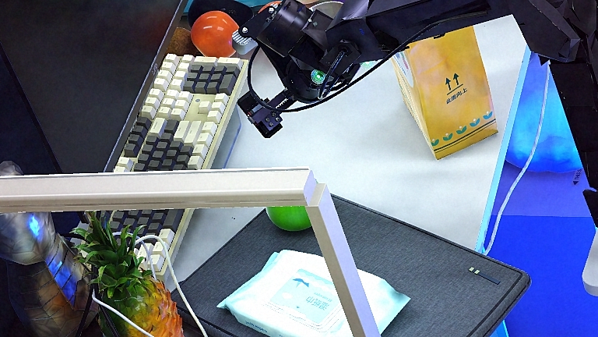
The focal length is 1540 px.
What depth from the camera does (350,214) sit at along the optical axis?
204.6cm

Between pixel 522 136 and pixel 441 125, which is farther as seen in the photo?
pixel 522 136

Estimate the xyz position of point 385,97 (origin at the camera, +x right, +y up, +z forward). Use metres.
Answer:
(0.126, 0.103, 2.254)

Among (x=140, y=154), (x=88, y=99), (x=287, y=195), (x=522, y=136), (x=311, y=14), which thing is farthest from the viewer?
(x=522, y=136)

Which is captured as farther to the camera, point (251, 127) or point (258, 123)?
point (251, 127)

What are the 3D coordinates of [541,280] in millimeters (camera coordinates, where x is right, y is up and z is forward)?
(418, -193, 2656)

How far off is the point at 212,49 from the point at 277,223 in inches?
16.57

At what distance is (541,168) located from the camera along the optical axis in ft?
8.532

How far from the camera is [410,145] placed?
2156 mm

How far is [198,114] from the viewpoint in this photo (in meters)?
2.274

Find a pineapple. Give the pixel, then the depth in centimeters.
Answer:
(156,317), 190.6 centimeters

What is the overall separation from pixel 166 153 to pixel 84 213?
0.300m

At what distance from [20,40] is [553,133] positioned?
105.2cm

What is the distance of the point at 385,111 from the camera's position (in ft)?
7.319

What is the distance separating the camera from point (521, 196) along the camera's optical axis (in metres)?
2.597

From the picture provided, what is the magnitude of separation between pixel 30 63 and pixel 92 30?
0.567ft

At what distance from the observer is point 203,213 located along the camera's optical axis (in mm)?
2170

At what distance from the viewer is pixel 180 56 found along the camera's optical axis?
237.9 centimetres
